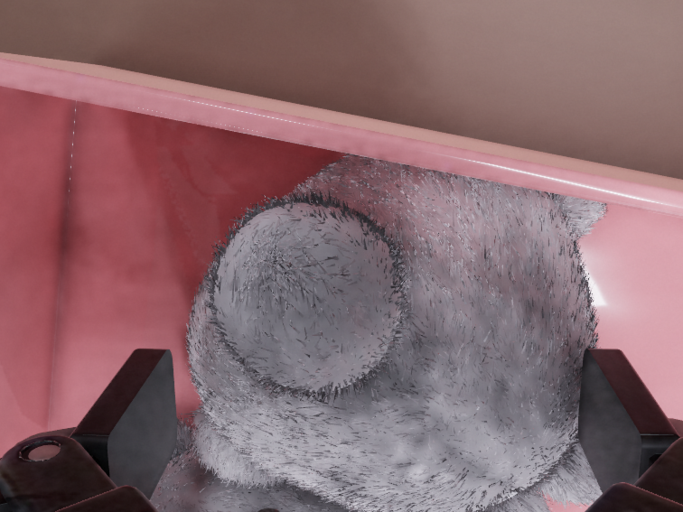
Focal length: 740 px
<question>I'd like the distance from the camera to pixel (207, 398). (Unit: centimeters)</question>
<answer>I'd estimate 17.0 cm.</answer>
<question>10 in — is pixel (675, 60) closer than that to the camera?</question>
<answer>Yes.</answer>
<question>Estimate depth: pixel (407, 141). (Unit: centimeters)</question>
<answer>It's roughly 10.6 cm from the lens.</answer>
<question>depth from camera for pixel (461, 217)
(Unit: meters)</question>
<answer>It's roughly 0.146 m from the lens.</answer>
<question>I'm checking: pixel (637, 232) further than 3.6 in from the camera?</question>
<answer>Yes.</answer>
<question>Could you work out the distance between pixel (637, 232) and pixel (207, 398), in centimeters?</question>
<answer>12.5 cm</answer>
